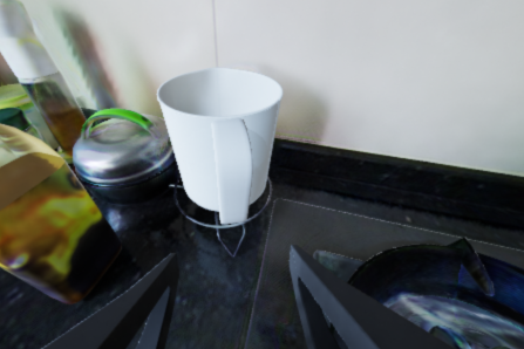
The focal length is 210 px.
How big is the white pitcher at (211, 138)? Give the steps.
Real span ≈ 17.1 cm
Opposite edges: (199, 206), (224, 68)
Span in the image = √((224 − 199)² + (206 − 68)²) = 140 px
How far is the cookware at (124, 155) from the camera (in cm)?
27.2
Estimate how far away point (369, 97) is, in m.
0.279
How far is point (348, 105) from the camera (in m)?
0.293
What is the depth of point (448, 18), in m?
0.213
